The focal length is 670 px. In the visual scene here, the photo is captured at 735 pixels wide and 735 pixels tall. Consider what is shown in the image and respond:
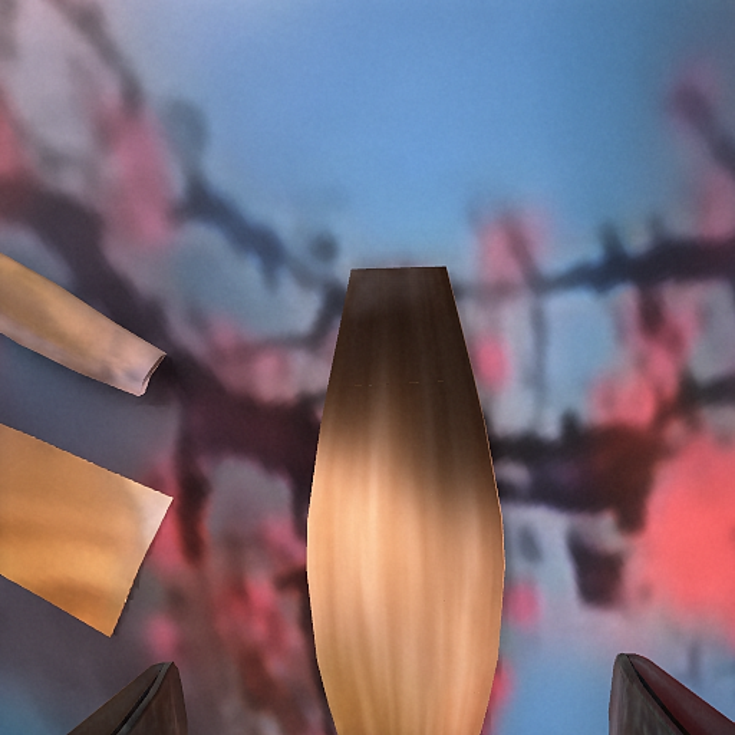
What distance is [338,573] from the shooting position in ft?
0.371

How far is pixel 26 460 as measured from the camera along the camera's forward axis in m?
0.113

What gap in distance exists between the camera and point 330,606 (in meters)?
0.114

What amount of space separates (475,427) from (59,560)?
75 mm

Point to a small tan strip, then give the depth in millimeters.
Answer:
(72, 340), 105 millimeters

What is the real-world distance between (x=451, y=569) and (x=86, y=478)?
2.49 inches

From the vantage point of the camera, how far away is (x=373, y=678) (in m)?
0.115

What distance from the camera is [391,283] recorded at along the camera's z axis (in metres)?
0.105

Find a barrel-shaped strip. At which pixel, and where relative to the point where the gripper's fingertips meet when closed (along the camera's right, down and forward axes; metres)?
(392,537), offset (0.001, -0.017, 0.020)

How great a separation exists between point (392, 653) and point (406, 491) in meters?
0.029

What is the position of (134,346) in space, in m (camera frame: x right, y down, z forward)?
(-0.037, -0.003, 0.107)

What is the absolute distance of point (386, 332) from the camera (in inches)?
4.17

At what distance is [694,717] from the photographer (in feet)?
0.238

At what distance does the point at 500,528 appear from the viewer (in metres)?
0.111

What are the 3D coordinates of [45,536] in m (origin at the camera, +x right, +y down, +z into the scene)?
(-0.055, 0.029, 0.115)
